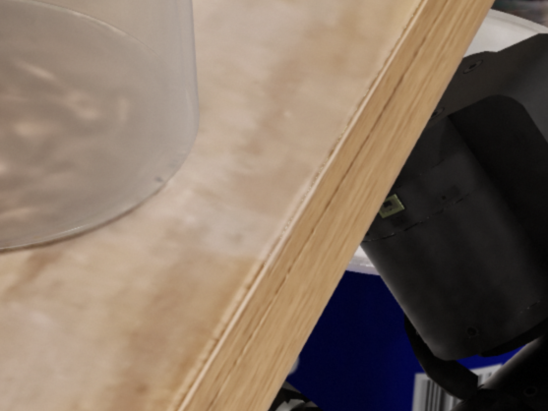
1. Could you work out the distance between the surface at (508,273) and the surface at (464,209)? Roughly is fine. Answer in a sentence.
The distance of the surface at (508,273) from the surface at (464,209) is about 2 cm.
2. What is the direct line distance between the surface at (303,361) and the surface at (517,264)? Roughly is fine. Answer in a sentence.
A string stretched from the surface at (303,361) to the surface at (517,264) would measure 50 cm.
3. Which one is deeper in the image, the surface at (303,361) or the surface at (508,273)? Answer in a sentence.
In terms of distance to the camera, between the surface at (508,273) and the surface at (303,361) the larger belongs to the surface at (303,361).
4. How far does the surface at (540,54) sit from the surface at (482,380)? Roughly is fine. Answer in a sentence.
Measured in 3D, the distance from the surface at (482,380) to the surface at (540,54) is 51 cm.
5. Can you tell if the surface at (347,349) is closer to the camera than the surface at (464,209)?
no
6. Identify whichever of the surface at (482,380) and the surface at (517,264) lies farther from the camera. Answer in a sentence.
Comparing the surface at (517,264) and the surface at (482,380), the more distant object is the surface at (482,380).
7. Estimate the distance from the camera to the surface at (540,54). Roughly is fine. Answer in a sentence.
Relative to the camera, the surface at (540,54) sits at a depth of 84 cm.
